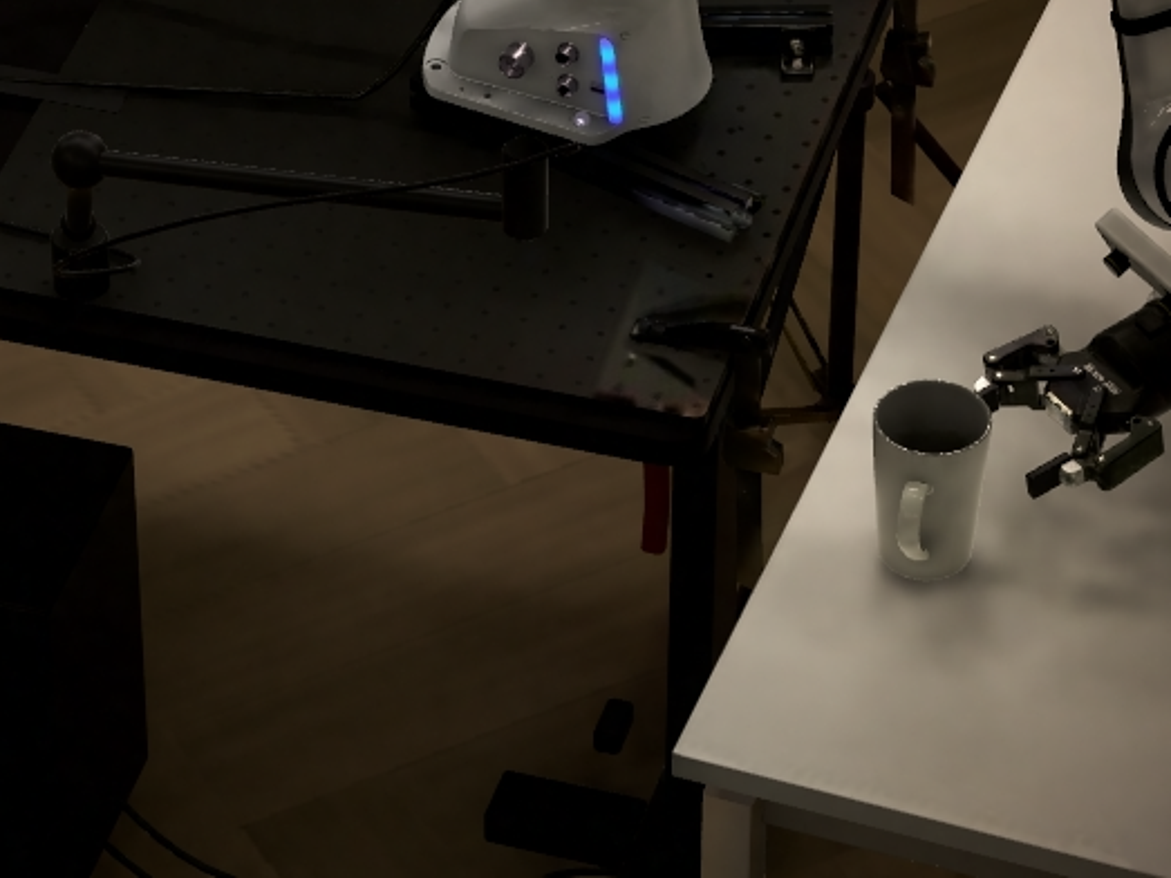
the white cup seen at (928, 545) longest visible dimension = 0.15 meters
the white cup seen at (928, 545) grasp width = 0.08 meters
